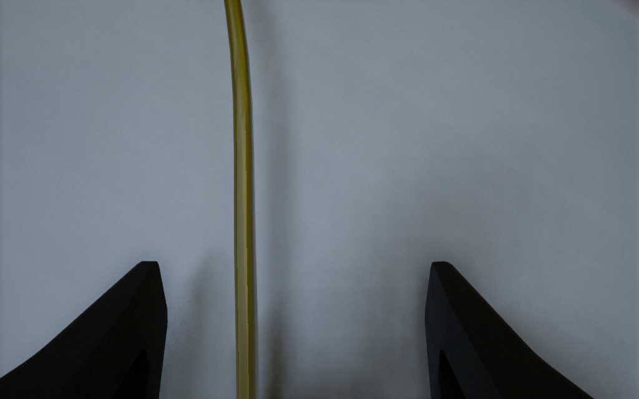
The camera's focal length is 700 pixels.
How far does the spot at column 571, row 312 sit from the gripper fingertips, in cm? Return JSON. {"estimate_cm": 6}
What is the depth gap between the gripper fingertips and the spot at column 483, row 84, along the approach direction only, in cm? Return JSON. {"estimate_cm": 5}
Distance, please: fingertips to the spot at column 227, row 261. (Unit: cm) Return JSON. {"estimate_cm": 3}
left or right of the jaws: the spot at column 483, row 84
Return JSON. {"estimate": "right"}
